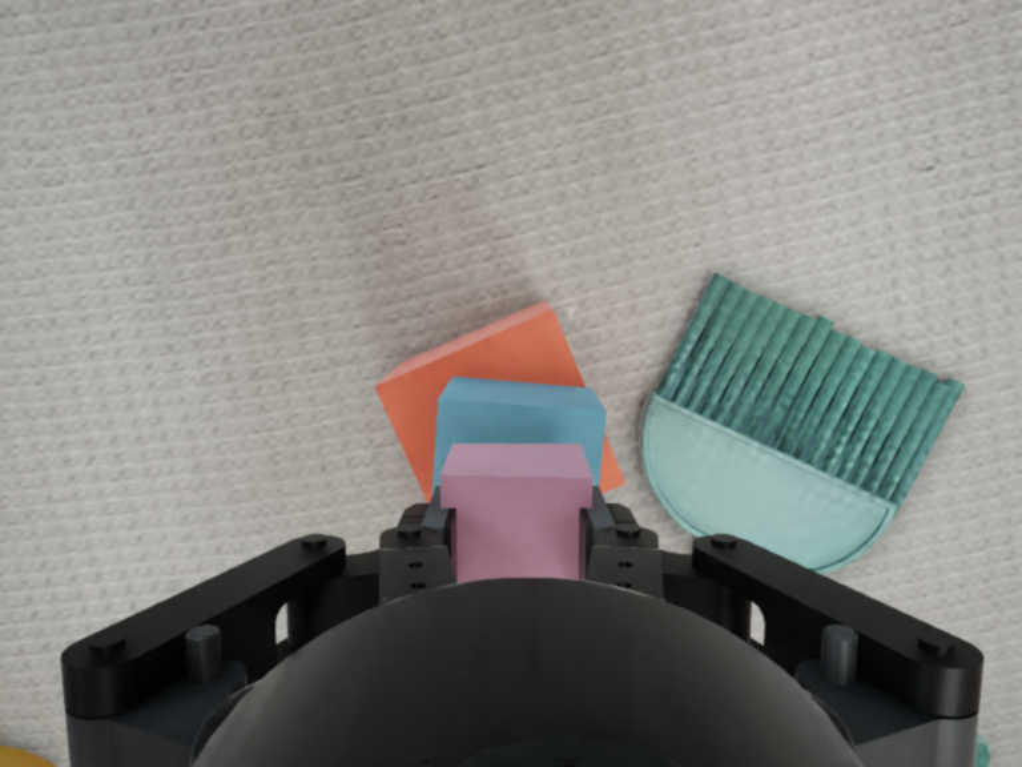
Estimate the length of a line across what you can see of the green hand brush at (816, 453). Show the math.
Physical size: about 12.1 cm
Edge pixels: (662, 379), (905, 497)
Size in pixels = sqrt((905 - 662)^2 + (497 - 379)^2) = 270 px
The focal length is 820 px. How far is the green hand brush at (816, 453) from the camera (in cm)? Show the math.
Depth = focal length * physical size / size in pixels = 820 * 12.1 / 270 = 36.7 cm
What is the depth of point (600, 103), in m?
0.346
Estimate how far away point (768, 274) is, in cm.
35.6
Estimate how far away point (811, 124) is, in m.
0.347
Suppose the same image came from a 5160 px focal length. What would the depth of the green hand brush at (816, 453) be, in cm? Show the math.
Depth = focal length * physical size / size in pixels = 5160 * 12.1 / 270 = 231.2 cm
